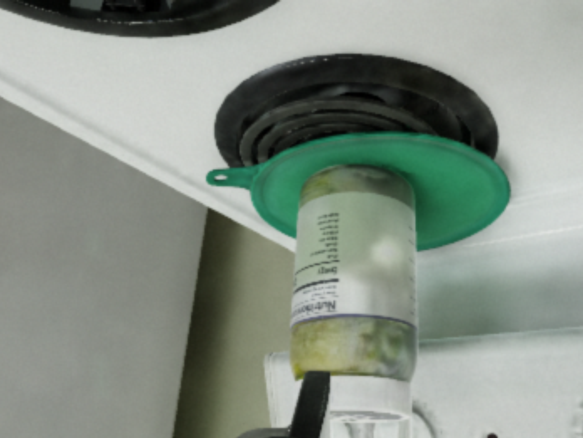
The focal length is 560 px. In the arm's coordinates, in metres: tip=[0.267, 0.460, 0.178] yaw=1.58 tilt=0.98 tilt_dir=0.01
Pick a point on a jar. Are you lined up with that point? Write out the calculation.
Jar: pixel (366, 269)
Spot straight below the gripper: above the picture
Error right in the picture ≈ -0.029 m
Error up in the picture ≈ -0.154 m
Picture right, in the arm's axes = (cos(yaw), sin(yaw)) = (cos(1.58), sin(1.58)) = (-0.009, 1.000)
Picture up, in the arm's axes = (-sin(yaw), cos(yaw)) = (-1.000, -0.009)
Move = error right × picture right + error up × picture up = -0.029 × (-0.009, 1.000) + (-0.154) × (-1.000, -0.009) = (0.154, -0.028) m
Target = tip + move = (0.267, 0.460) + (0.154, -0.028) = (0.421, 0.432) m
Length of the move = √(0.154² + (-0.028)²) = 0.157 m
Lined up (within 0.02 m)? 0.157 ≥ 0.02, so no
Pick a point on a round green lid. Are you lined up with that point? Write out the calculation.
Round green lid: pixel (448, 187)
Spot straight below the gripper: above the picture
Error right in the picture ≈ 0.027 m
Error up in the picture ≈ -0.192 m
Picture right, in the arm's axes = (cos(yaw), sin(yaw)) = (cos(1.58), sin(1.58)) = (-0.009, 1.000)
Picture up, in the arm's axes = (-sin(yaw), cos(yaw)) = (-1.000, -0.009)
Move = error right × picture right + error up × picture up = 0.027 × (-0.009, 1.000) + (-0.192) × (-1.000, -0.009) = (0.192, 0.029) m
Target = tip + move = (0.267, 0.460) + (0.192, 0.029) = (0.459, 0.489) m
Length of the move = √(0.192² + 0.029²) = 0.194 m
Lined up (within 0.02 m)? 0.194 ≥ 0.02, so no
